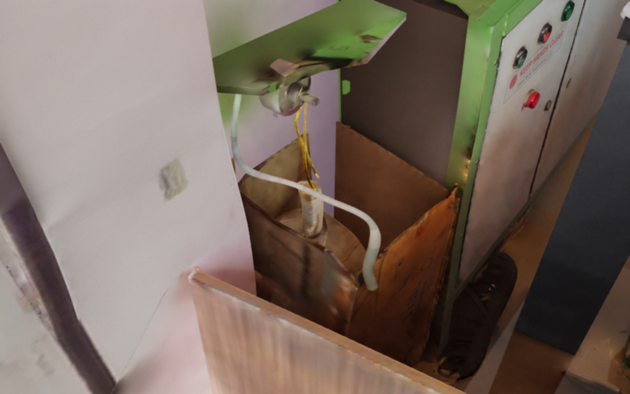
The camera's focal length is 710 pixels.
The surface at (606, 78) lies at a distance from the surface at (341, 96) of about 0.782 metres.
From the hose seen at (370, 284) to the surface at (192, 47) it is 0.479 metres.
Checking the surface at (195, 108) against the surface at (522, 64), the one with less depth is the surface at (195, 108).
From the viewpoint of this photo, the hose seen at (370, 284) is 1.019 metres away.
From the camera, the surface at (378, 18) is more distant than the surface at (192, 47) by 0.278 metres.
